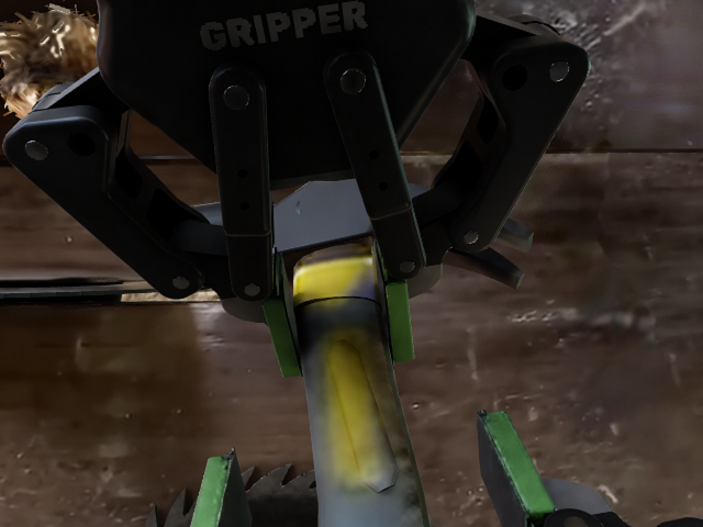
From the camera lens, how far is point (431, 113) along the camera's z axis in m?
0.337

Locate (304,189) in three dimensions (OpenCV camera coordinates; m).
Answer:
(-0.018, -0.029, 0.211)

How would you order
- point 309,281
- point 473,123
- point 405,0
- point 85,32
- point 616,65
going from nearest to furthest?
point 405,0 < point 473,123 < point 309,281 < point 85,32 < point 616,65

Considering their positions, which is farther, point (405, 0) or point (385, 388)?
point (385, 388)

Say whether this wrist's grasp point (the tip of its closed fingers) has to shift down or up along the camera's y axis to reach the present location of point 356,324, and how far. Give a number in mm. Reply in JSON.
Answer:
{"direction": "up", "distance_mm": 34}

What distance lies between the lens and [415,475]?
14.8 cm

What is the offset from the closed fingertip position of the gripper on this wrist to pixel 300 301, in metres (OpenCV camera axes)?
(-0.020, -0.041, 0.026)

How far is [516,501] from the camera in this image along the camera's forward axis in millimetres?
119

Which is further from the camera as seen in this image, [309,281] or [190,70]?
[309,281]

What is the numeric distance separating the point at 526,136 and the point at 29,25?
11.62 inches

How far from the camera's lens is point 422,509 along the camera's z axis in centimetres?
14.2

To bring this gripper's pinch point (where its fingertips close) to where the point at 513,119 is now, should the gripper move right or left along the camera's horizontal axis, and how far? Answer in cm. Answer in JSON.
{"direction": "right", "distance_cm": 3.6}

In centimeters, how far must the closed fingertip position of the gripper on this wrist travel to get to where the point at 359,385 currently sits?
1.8

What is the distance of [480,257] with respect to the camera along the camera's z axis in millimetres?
205

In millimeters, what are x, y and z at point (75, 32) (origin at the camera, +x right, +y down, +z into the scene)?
(-154, -129, 303)

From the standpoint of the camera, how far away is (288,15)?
0.369 ft

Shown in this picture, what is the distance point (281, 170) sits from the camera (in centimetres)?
13.4

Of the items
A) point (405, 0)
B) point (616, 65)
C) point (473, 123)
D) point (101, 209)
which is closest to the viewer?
point (405, 0)

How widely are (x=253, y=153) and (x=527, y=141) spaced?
2.64 inches

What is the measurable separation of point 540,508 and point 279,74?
0.109 m

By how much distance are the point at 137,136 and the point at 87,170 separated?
0.227 m

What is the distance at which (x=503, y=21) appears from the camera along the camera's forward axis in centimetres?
12.7

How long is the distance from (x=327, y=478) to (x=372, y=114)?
0.096m

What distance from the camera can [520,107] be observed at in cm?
12.8

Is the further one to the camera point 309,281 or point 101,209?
point 309,281

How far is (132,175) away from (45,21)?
0.216 meters

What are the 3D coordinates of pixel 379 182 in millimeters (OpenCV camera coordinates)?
(7, -20, 132)
